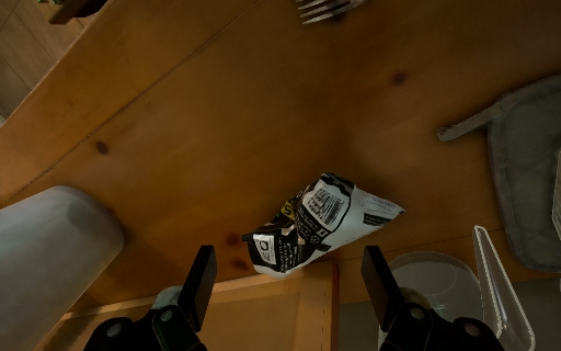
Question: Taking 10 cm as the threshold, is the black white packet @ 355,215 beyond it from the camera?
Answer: yes

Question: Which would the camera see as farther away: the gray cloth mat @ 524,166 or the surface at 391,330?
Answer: the gray cloth mat @ 524,166

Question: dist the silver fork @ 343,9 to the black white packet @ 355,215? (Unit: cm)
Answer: 17 cm

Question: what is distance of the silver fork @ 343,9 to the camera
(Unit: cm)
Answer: 20 cm

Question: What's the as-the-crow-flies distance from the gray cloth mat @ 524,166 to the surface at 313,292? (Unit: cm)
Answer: 25 cm

